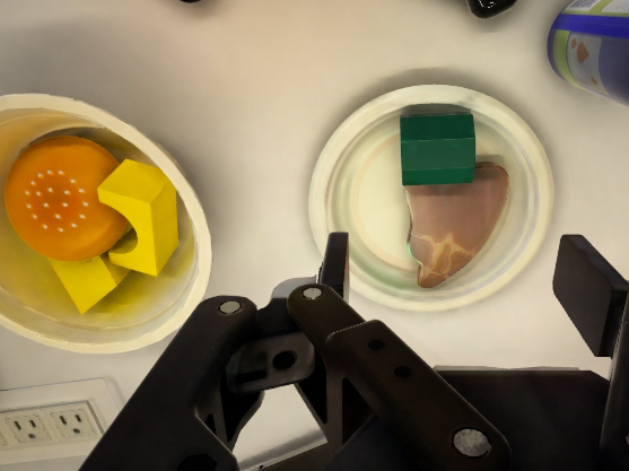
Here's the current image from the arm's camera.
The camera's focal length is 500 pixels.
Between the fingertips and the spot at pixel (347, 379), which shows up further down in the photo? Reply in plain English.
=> The spot at pixel (347, 379) is further down in the photo.
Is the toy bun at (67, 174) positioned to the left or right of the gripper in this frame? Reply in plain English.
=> To grasp the toy bun at (67, 174), the jaws have to slide left.
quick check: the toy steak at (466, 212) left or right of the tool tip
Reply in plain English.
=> With the gripper as reference, the toy steak at (466, 212) sits to the right.
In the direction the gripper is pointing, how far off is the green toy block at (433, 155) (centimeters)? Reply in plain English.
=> The along-axis distance from the fingertips to the green toy block at (433, 155) works out to 10.6 cm.
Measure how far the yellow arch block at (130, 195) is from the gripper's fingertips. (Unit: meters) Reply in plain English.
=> Straight-line range from the fingertips to the yellow arch block at (130, 195): 0.184 m.
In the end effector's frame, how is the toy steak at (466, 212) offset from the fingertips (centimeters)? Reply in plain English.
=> Using the gripper's own axes, the move from the fingertips to the toy steak at (466, 212) is 3.4 cm to the right, 3.9 cm down and 13.4 cm forward.
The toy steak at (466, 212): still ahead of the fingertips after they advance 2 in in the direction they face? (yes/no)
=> Yes.
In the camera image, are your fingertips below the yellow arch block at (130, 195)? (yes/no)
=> Yes.
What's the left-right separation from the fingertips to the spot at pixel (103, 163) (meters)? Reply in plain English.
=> The side-to-side move that centers the gripper on the spot at pixel (103, 163) is 0.179 m to the left.
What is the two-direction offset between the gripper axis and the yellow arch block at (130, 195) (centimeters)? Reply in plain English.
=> Aligning the claw with the yellow arch block at (130, 195) in the gripper's frame takes 15.5 cm to the left and 1.4 cm down.
